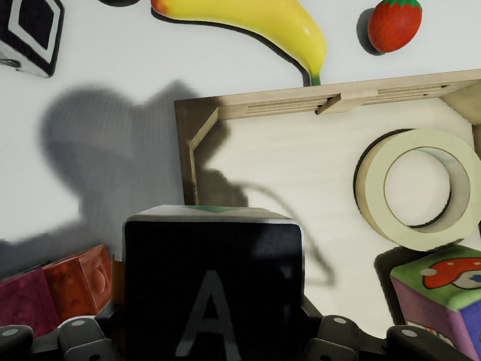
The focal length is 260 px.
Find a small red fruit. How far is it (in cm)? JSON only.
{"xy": [401, 19], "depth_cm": 22.7}
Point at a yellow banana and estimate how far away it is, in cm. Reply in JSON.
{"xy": [302, 41], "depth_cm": 23.1}
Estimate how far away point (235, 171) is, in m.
0.258
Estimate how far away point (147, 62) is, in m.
0.266
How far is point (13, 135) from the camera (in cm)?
26.4
